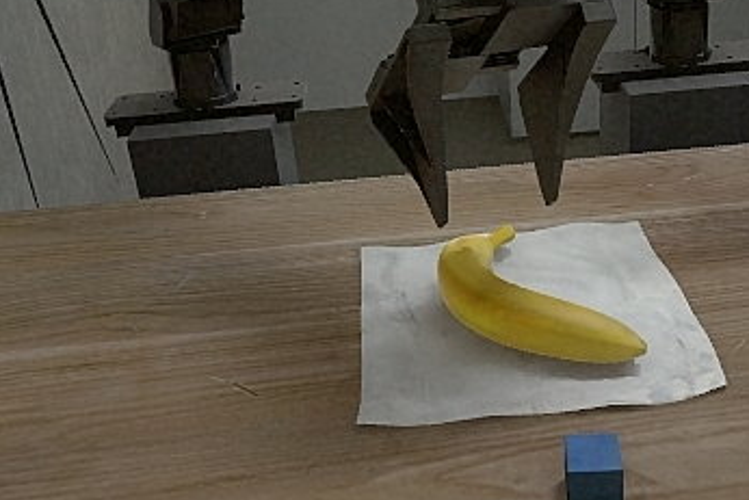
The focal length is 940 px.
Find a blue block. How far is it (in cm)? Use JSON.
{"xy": [594, 477], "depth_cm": 42.8}
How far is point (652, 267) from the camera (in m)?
0.633
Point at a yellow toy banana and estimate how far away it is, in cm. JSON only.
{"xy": [522, 312], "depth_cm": 53.7}
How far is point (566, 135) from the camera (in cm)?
52.6
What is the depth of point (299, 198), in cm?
76.8
